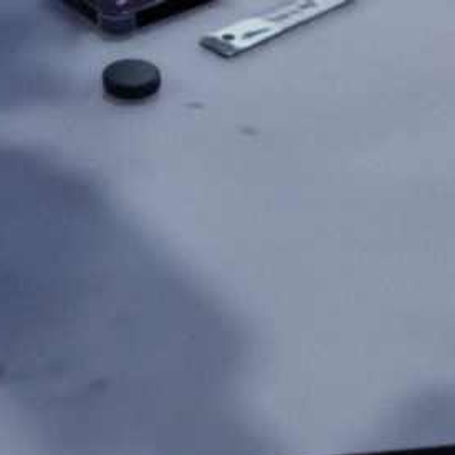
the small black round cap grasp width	0.02m
